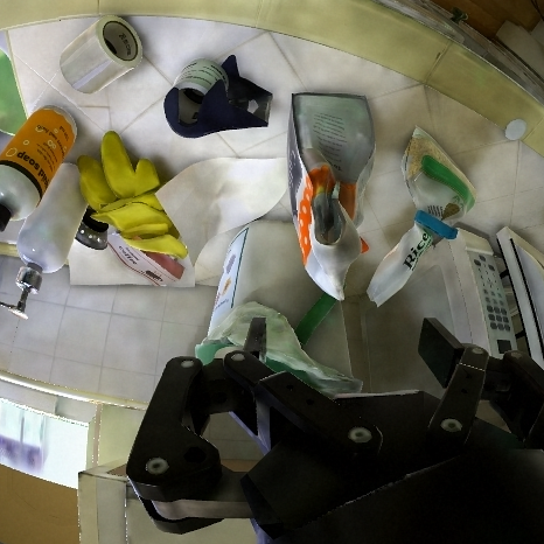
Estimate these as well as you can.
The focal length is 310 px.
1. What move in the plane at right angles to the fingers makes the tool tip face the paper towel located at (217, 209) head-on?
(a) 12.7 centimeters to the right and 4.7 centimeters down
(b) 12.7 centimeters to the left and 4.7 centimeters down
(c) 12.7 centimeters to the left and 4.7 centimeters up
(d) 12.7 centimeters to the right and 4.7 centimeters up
(c)
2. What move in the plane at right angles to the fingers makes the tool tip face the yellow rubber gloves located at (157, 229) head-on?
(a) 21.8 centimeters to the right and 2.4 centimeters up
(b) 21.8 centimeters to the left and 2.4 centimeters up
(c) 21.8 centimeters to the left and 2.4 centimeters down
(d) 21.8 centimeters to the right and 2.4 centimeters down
(b)
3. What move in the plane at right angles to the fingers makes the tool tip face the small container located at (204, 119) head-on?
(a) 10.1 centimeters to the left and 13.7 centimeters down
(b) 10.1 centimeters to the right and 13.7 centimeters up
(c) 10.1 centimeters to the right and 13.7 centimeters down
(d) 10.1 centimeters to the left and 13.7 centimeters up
(d)
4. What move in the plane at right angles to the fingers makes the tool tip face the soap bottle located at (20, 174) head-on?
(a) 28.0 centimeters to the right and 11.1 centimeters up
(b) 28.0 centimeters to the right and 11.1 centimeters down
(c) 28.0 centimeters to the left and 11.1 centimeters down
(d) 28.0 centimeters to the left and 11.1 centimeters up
(d)
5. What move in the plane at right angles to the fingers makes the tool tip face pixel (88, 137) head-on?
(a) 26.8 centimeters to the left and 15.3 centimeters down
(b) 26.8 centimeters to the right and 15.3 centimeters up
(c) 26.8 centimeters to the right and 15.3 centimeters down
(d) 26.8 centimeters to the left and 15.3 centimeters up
(d)
